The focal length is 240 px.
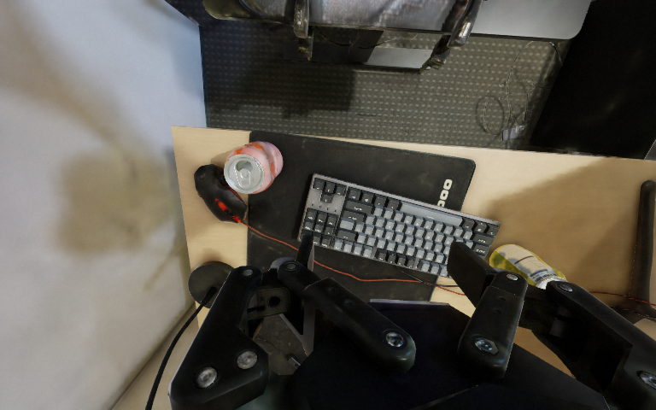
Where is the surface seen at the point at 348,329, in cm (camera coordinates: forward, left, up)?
(7.5, -0.6, -3.8)

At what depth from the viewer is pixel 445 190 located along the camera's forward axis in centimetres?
44.5

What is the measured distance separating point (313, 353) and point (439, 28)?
19.20 inches

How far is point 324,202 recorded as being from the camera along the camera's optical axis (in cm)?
44.0

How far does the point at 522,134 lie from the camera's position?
113.5 centimetres

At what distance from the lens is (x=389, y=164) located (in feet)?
1.420

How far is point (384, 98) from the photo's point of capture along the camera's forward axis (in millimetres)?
1108

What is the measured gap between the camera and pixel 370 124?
1148 mm

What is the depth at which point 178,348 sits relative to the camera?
0.947m

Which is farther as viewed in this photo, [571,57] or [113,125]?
[571,57]

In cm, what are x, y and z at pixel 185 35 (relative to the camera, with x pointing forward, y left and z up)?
(94.9, 55.7, 66.4)

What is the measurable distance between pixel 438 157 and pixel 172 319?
3.828ft

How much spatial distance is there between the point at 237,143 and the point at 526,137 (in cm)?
131.8

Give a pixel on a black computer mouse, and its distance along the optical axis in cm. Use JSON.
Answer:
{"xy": [216, 189], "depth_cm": 42.9}

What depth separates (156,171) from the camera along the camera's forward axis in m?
0.852

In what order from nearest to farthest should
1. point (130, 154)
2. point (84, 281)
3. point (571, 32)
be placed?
1. point (571, 32)
2. point (84, 281)
3. point (130, 154)

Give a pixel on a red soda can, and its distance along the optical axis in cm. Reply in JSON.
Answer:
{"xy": [257, 161], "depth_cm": 32.0}

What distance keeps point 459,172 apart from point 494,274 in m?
0.363

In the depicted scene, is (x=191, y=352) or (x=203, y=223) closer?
(x=191, y=352)

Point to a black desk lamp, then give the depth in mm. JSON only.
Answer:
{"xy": [212, 282], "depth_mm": 512}
